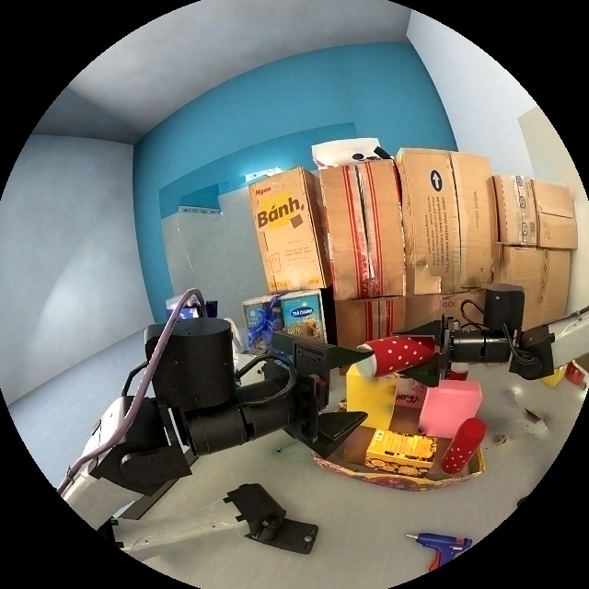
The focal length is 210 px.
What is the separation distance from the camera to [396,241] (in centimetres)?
54.1

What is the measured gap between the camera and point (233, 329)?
1.456 metres

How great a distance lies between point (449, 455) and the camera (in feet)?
0.786

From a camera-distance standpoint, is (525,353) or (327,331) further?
(327,331)

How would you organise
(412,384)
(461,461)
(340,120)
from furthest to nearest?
(340,120) > (412,384) > (461,461)

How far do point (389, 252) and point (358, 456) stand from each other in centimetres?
52.9

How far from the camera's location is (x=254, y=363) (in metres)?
0.173

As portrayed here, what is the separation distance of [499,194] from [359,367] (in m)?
0.723

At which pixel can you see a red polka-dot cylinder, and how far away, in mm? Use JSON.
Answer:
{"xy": [468, 444], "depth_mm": 205}

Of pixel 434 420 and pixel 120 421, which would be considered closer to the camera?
pixel 120 421

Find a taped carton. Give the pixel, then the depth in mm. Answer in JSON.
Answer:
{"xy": [510, 212], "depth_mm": 395}

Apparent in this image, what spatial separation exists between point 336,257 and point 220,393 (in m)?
0.553

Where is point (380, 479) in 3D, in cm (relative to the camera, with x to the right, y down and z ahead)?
(16.5, 35.6, 27.4)

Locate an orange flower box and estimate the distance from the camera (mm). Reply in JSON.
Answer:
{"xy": [422, 453], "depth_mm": 256}

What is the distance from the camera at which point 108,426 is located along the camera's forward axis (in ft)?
0.335

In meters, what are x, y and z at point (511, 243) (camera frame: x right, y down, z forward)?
(0.702, -0.165, 0.417)

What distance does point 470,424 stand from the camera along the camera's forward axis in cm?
22.9

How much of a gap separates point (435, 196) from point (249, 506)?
2.715 ft

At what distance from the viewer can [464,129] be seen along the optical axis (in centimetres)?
84.0

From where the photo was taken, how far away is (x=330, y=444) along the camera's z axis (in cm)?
19.5
